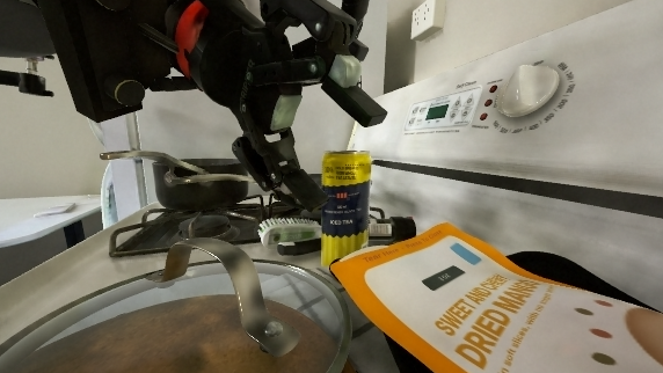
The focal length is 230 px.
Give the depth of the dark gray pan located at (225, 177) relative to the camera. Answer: approximately 28.6 cm
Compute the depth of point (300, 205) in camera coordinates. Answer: approximately 39.2 cm
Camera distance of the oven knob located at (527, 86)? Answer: approximately 23.9 cm
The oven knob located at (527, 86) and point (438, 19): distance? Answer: approximately 53.5 cm
